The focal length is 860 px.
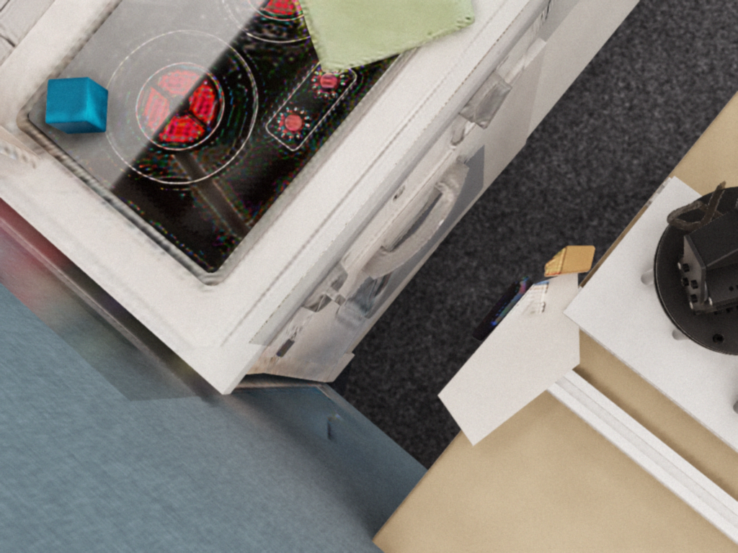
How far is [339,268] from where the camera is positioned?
0.630 meters

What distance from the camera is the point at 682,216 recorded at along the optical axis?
472 millimetres

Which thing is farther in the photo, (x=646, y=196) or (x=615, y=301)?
(x=646, y=196)

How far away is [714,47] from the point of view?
108.3 centimetres

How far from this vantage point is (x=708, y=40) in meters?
1.085

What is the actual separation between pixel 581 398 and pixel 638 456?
4.8 centimetres

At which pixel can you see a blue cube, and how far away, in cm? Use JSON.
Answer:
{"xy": [86, 104], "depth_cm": 56.6}

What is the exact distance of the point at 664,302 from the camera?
470 millimetres

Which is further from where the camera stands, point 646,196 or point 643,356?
point 646,196

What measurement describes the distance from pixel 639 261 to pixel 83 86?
37.7 cm

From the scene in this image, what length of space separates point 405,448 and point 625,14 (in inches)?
23.27

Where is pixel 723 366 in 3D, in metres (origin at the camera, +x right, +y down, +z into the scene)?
(0.217, 0.055, 0.530)

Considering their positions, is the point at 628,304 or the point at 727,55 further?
the point at 727,55

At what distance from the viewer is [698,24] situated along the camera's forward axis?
3.572ft

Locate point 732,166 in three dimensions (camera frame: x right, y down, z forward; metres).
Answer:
(0.238, -0.072, 0.567)

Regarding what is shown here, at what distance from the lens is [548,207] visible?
3.562 ft

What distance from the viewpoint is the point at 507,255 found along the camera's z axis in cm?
108.5

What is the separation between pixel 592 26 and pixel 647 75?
23.0 centimetres
